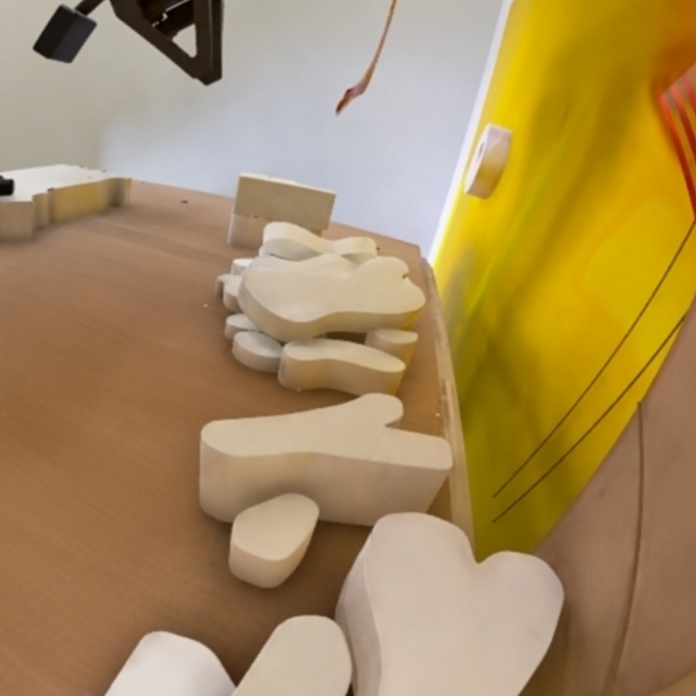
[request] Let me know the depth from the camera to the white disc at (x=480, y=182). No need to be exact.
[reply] Around 47 cm.
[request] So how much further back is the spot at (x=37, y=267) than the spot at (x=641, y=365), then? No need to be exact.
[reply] Around 4 cm.
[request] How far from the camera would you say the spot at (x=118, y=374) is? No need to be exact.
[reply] Around 12 cm.
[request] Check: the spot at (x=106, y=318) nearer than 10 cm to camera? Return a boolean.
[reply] False
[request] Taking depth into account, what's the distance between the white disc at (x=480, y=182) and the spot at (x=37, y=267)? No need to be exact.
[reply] Around 48 cm.
